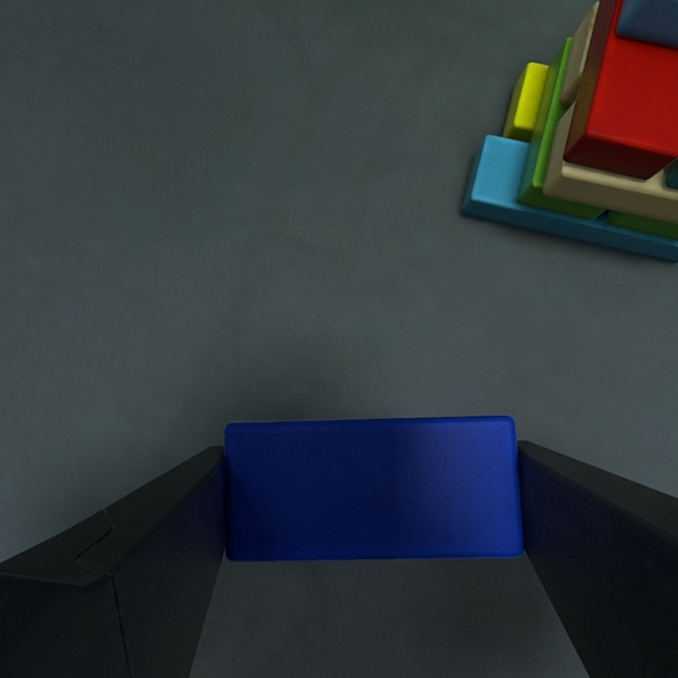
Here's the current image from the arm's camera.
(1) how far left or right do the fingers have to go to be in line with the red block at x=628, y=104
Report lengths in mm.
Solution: 76 mm to the right.
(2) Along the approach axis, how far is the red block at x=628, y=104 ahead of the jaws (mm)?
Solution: Around 64 mm.
